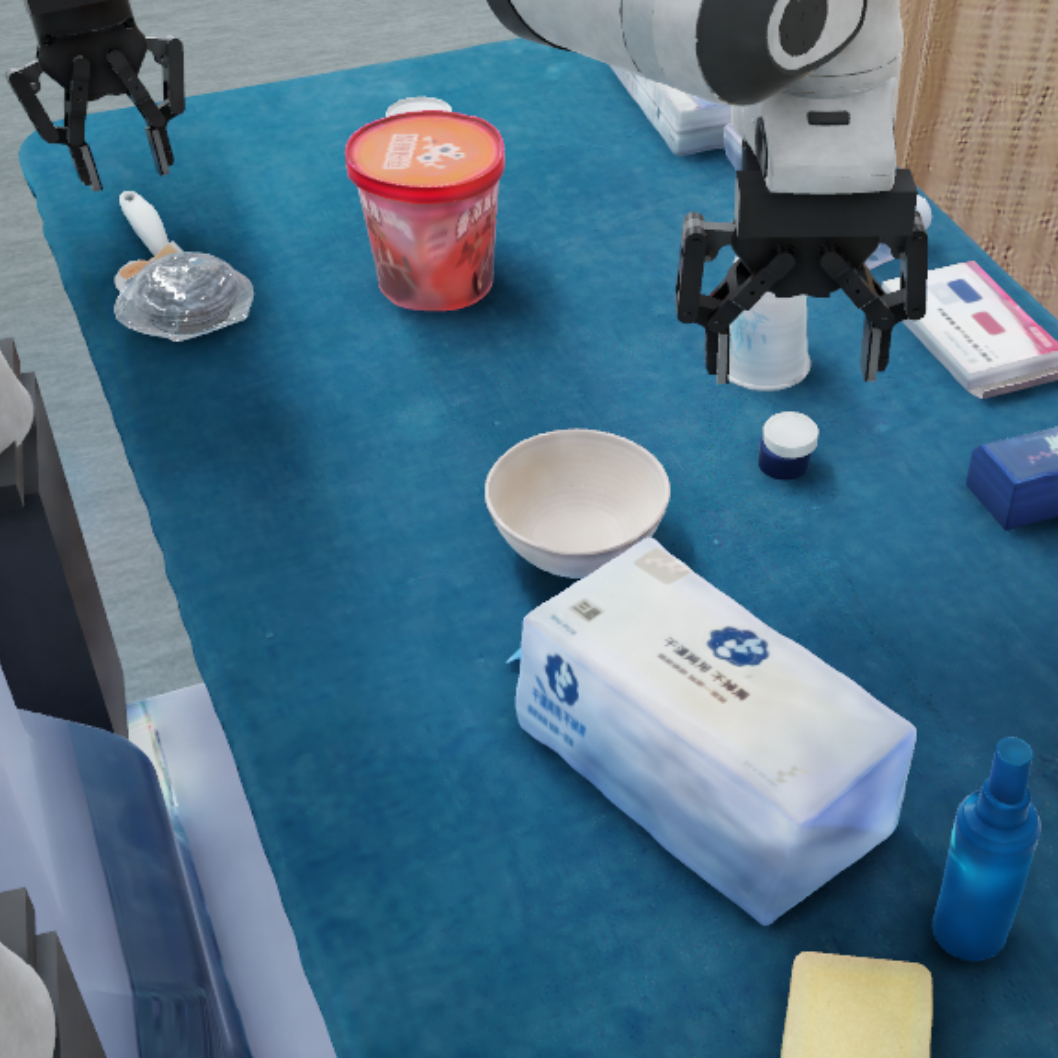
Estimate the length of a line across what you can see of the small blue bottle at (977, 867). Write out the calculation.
Physical size ≈ 4.1 cm
Edges: (946, 860), (1026, 880)
Size in pixels = sqrt((1026 - 946)^2 + (880 - 860)^2) = 82 px
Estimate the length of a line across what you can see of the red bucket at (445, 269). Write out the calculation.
Physical size ≈ 9.5 cm
Edges: (371, 250), (495, 244)
Size in pixels = sqrt((495 - 371)^2 + (250 - 244)^2) = 124 px
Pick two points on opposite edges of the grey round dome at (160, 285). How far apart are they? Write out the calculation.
Physical size ≈ 7.7 cm
Edges: (128, 328), (187, 251)
Size in pixels = sqrt((187 - 128)^2 + (328 - 251)^2) = 97 px
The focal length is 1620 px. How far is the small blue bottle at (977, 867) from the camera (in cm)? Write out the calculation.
Distance from the camera = focal length * physical size / size in pixels = 1620 * 4.1 / 82 = 81.0 cm
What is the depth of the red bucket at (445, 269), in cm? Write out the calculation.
Distance from the camera = focal length * physical size / size in pixels = 1620 * 9.5 / 124 = 124.1 cm
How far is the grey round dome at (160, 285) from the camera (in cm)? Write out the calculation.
Distance from the camera = focal length * physical size / size in pixels = 1620 * 7.7 / 97 = 128.6 cm
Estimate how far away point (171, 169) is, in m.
1.408
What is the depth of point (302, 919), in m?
0.859
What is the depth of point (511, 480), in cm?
107.1
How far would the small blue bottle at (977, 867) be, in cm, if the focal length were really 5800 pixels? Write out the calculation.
Distance from the camera = focal length * physical size / size in pixels = 5800 * 4.1 / 82 = 290.0 cm
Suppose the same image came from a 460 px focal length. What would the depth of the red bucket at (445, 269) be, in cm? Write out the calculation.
Distance from the camera = focal length * physical size / size in pixels = 460 * 9.5 / 124 = 35.2 cm
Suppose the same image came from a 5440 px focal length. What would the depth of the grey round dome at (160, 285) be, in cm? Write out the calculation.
Distance from the camera = focal length * physical size / size in pixels = 5440 * 7.7 / 97 = 431.8 cm
